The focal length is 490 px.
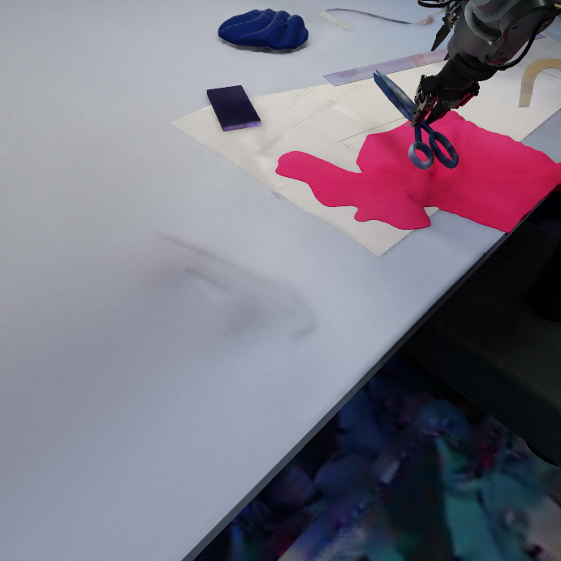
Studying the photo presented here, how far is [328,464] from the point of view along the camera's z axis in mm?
1327

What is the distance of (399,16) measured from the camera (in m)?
1.399

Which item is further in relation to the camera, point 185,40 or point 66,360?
point 185,40

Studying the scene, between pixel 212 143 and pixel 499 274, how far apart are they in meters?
0.939

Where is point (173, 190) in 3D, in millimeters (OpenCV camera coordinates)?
(-192, -161, 866)

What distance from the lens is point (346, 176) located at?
35.06 inches

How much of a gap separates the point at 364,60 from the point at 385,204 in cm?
55.7

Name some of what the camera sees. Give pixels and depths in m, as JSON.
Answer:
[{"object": "tan curved ruler", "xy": [550, 63], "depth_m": 1.219}, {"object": "bright pink cloth", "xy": [402, 192], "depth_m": 0.861}, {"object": "white pattern paper sheet", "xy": [339, 124], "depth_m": 1.018}, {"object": "clear pinkish straight ruler", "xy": [365, 70], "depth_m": 1.129}, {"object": "dark rectangular block", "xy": [230, 104], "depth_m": 1.039}]

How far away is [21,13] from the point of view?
1360 millimetres

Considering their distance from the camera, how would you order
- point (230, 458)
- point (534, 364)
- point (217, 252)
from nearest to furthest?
point (230, 458), point (217, 252), point (534, 364)

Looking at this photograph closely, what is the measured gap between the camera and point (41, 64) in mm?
1163

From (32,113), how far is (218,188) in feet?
1.581

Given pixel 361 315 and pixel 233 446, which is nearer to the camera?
pixel 233 446

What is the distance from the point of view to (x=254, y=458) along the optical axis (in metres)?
0.560

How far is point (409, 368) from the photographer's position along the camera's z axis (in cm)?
154.2

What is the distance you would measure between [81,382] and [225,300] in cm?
22.0

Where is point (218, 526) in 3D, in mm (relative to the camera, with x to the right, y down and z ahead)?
(-66, 260, 520)

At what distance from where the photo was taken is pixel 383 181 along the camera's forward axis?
88.3 cm
